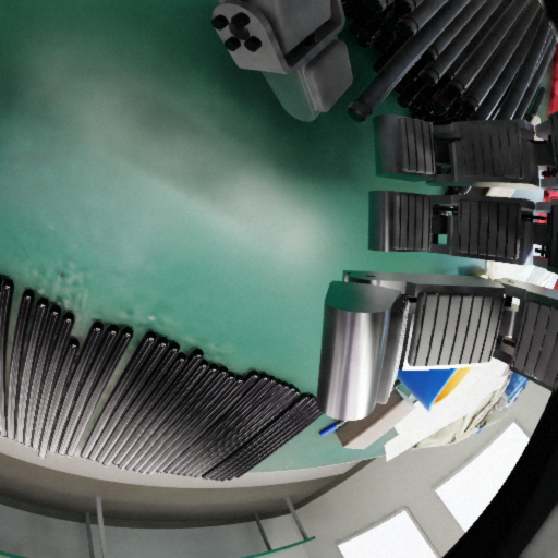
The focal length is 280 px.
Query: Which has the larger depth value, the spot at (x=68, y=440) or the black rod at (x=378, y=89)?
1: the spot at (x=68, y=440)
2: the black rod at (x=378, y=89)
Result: 1
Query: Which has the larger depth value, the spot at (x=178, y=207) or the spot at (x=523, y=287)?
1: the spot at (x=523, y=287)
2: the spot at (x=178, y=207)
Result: 2
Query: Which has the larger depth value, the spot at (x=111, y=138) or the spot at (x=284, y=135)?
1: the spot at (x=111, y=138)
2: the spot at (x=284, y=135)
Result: 2
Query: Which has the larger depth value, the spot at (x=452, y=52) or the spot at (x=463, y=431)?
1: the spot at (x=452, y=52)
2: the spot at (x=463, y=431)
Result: 2
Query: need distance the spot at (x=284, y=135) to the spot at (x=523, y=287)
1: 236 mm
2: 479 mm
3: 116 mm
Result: 3
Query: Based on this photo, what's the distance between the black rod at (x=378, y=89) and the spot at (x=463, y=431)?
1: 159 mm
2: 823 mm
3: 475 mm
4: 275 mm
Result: 2
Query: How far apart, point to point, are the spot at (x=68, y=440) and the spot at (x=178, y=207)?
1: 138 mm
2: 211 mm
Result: 2
